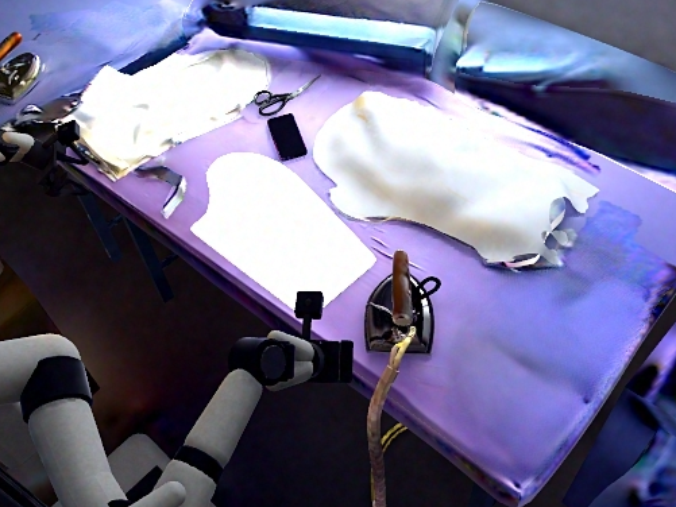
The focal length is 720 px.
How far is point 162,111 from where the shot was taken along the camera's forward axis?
1919mm

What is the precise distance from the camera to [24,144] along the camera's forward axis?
1.42m

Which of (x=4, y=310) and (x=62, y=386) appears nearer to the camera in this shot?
(x=62, y=386)

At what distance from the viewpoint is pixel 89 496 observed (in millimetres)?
833

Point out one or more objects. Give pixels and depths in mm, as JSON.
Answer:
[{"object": "black iron", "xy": [398, 310], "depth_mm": 1370}, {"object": "metal iron", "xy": [2, 80], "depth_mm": 2066}, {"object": "grey fabric strip", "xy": [161, 171], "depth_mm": 1793}]

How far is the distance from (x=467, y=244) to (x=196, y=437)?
34.76 inches

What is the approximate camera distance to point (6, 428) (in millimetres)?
1097

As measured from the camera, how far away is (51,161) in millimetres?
1454

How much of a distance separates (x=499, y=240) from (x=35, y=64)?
1.50 metres

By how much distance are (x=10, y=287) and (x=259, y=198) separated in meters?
0.74

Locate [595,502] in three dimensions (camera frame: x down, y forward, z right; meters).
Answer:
(0.484, 1.412, 0.501)

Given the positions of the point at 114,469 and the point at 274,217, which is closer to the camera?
the point at 274,217

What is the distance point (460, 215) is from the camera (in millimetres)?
1610

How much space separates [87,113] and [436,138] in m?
0.95

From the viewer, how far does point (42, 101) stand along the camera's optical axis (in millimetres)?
2054

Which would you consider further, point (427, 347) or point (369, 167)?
point (369, 167)

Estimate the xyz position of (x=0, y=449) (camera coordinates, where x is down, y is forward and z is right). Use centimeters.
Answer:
(31.2, 111.5, -53.5)

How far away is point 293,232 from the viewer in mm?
1655
